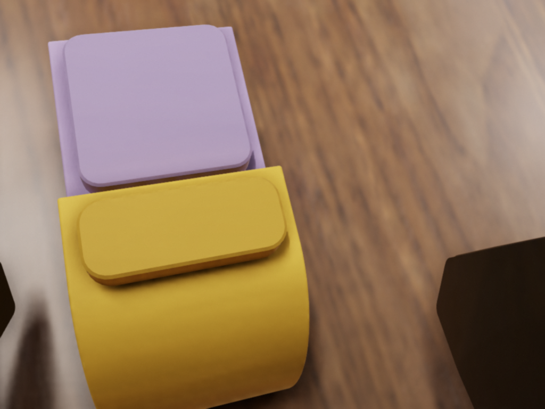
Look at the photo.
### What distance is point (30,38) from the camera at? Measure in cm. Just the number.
12.4

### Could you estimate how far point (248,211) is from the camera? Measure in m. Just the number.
0.073

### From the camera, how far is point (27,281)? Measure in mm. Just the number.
107

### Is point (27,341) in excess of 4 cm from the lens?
Yep.

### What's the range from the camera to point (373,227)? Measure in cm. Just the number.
12.3

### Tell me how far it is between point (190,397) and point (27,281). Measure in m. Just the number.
0.045

